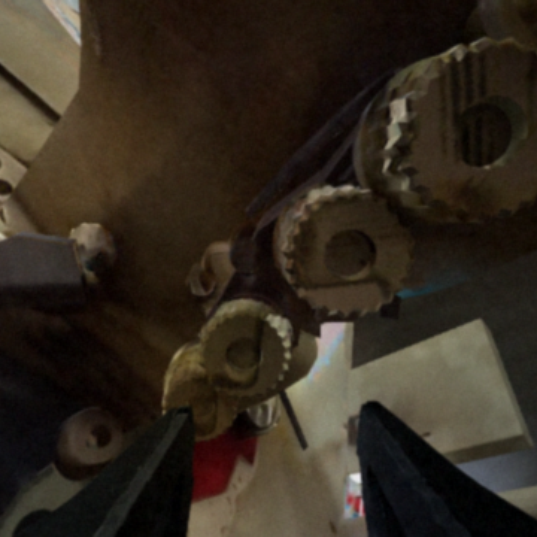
Set the gripper width for the tan sewing machine knob at column 245, row 330: how wide is it? (in mm) 25
camera to the tan sewing machine knob at column 245, row 330 distance pls
(in mm) 107
